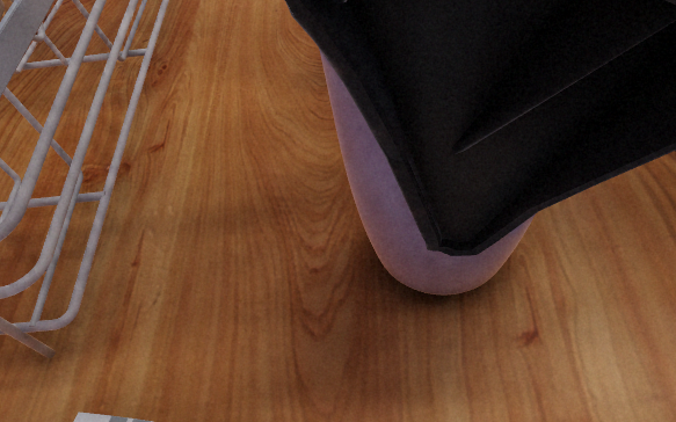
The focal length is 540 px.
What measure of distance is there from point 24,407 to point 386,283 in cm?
14.6

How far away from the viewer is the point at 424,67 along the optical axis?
0.089 m

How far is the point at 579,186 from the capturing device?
9.9 cm

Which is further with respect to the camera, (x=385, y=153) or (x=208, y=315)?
(x=208, y=315)

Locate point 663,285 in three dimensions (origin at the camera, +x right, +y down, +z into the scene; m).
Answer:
(0.127, 0.029, 0.210)

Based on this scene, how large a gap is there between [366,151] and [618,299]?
124 mm

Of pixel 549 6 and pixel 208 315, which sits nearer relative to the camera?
pixel 549 6

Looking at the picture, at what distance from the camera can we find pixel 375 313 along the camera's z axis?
215 mm

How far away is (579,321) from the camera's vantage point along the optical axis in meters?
0.204

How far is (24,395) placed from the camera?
206 millimetres

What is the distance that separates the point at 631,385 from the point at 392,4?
168 mm

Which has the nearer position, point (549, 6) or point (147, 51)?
point (549, 6)

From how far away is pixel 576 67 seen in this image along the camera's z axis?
7.5 centimetres

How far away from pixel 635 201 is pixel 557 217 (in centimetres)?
3.6

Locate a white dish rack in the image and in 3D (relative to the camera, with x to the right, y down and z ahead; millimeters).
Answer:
(22, 14), at (-92, -58, 159)

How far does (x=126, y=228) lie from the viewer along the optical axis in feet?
0.842

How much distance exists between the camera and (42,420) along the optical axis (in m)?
0.199

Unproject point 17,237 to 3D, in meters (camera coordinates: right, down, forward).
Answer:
(-0.154, 0.013, 0.260)
